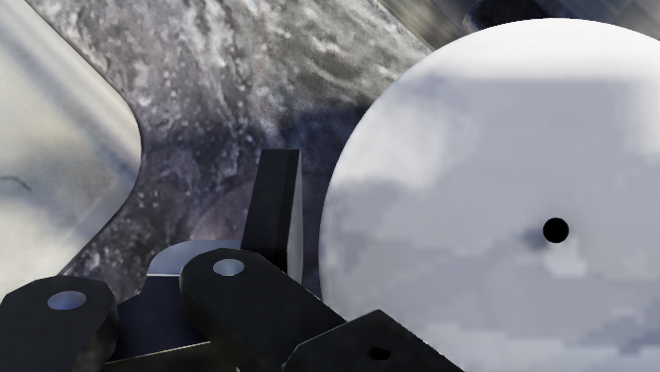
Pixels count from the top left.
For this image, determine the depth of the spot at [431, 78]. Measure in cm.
The camera is 14.7 cm from the spot at [431, 78].
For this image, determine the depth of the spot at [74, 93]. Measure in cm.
The camera is 48.2 cm from the spot at [74, 93].
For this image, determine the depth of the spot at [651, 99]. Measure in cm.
The camera is 14.5 cm from the spot at [651, 99].
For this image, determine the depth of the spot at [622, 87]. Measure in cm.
The camera is 14.5 cm from the spot at [622, 87].
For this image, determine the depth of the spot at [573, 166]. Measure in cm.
The camera is 14.4 cm from the spot at [573, 166].
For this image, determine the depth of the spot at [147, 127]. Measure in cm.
The camera is 33.4 cm from the spot at [147, 127].
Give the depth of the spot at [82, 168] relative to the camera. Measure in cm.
The camera is 48.1 cm from the spot at [82, 168].
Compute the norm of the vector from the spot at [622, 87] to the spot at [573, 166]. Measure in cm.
1.5 cm
